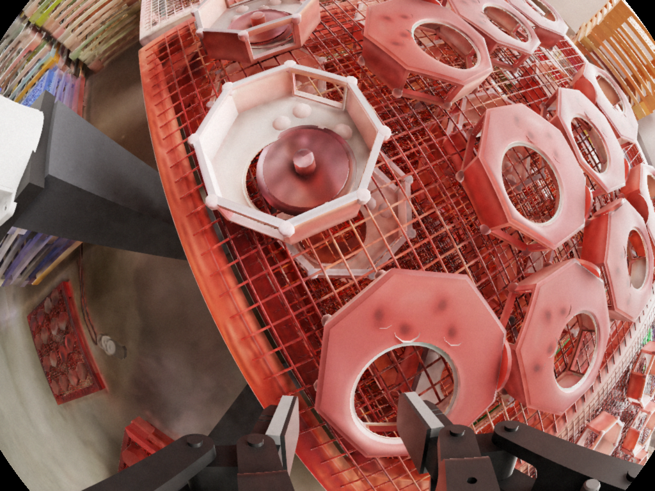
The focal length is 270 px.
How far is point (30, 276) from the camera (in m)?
0.736
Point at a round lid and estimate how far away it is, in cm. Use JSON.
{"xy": [323, 161], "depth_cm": 17.7}
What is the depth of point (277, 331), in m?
0.229
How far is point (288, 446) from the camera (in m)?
0.076
